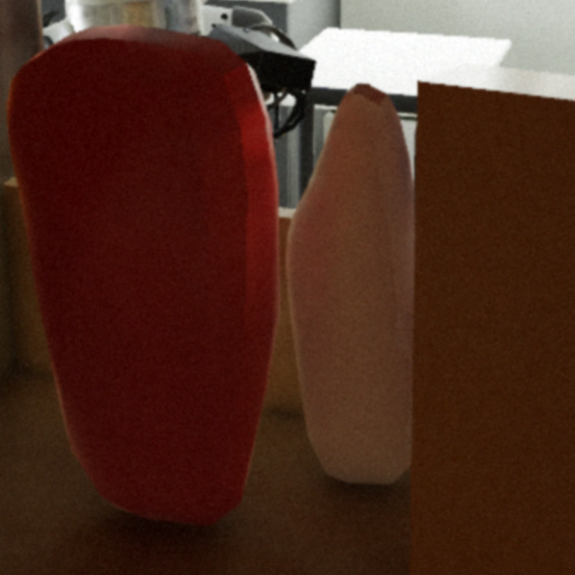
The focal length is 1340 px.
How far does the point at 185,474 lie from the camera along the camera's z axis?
470 mm

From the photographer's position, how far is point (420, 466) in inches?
14.64

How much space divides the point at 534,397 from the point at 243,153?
12.2 centimetres

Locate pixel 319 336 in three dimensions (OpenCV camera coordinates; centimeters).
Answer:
(1.1, 1.7, 48.6)

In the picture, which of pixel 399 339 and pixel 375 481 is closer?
pixel 399 339

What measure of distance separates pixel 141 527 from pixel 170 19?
1.379 feet

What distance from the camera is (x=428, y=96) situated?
329 mm

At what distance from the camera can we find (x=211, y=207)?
1.370ft

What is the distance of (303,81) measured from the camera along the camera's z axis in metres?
0.850

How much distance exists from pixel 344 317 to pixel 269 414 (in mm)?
105

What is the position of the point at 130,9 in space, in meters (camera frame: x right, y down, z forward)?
(-0.097, -0.172, 0.818)

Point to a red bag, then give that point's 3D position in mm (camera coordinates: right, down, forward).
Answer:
[136, 129], at (-47, -49, 408)

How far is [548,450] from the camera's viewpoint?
35.8cm

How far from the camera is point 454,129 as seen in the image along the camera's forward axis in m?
0.330

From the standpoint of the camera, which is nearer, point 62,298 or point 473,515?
point 473,515

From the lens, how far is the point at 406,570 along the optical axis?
0.474 m

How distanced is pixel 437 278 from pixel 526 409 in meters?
0.042

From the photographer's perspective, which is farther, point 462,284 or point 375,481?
point 375,481
